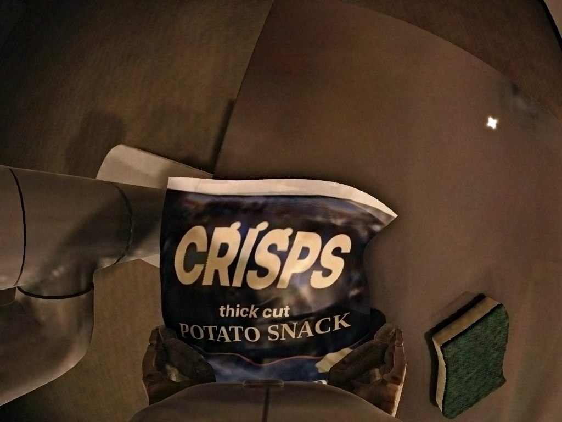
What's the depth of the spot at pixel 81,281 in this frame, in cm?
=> approx. 25.4 cm
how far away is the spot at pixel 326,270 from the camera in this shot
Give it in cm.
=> approx. 14.3 cm
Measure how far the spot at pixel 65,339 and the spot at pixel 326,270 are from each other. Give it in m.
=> approx. 0.342 m
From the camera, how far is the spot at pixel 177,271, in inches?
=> approx. 5.5 in
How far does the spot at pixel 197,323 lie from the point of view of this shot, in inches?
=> approx. 5.2 in
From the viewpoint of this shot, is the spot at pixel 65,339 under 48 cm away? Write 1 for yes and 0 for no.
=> 1
